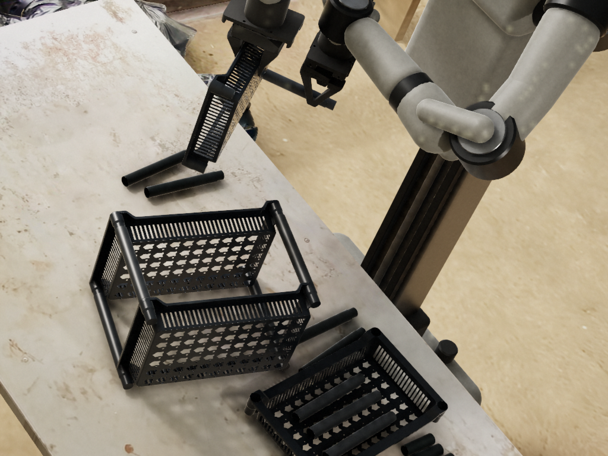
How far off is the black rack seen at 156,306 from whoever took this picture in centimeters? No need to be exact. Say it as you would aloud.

two hundred six centimetres

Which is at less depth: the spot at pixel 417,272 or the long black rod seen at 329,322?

the long black rod seen at 329,322

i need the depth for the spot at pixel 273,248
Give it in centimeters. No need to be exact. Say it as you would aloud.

two hundred forty centimetres

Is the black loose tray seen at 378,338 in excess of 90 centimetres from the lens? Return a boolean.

true

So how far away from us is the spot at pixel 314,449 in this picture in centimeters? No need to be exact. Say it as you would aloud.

two hundred seventeen centimetres

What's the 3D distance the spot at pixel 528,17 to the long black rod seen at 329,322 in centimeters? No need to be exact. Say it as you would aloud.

fifty-four centimetres

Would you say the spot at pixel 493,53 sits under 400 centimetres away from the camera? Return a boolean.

true

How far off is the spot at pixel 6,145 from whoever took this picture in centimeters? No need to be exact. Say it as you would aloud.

two hundred thirty-seven centimetres

